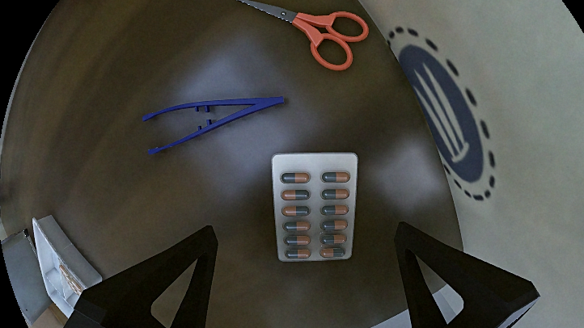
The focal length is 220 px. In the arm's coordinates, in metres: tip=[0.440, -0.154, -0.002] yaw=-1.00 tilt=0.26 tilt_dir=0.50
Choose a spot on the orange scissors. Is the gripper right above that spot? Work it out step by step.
Orange scissors: at (304, 23)
Spot straight below the gripper: (304, 207)
Gap right in the image ~ 0.003 m
Gap up in the image ~ 0.124 m
Image right, in the arm's axes = (cos(yaw), sin(yaw)) = (cos(-1.00), sin(-1.00)) = (0.540, -0.841)
Image up, in the arm's axes = (-sin(yaw), cos(yaw)) = (0.841, 0.540)
Move = gap right * image right + gap up * image up = 0.003 * (0.540, -0.841) + 0.124 * (0.841, 0.540) = (0.106, 0.064) m
New position = tip + move = (0.440, -0.154) + (0.106, 0.064) = (0.546, -0.090) m
Length of the move = sqrt(0.106**2 + 0.064**2) = 0.124 m
Lined up (within 0.02 m)? 0.124 >= 0.02, so no
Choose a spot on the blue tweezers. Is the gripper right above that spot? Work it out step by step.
Blue tweezers: at (251, 110)
Spot straight below the gripper: (304, 207)
Gap right in the image ~ -0.032 m
Gap up in the image ~ 0.065 m
Image right, in the arm's axes = (cos(yaw), sin(yaw)) = (cos(-1.00), sin(-1.00)) = (0.540, -0.841)
Image up, in the arm's axes = (-sin(yaw), cos(yaw)) = (0.841, 0.540)
Move = gap right * image right + gap up * image up = -0.032 * (0.540, -0.841) + 0.065 * (0.841, 0.540) = (0.037, 0.062) m
New position = tip + move = (0.440, -0.154) + (0.037, 0.062) = (0.477, -0.092) m
Length of the move = sqrt(0.037**2 + 0.062**2) = 0.072 m
Lined up (within 0.02 m)? 0.072 >= 0.02, so no
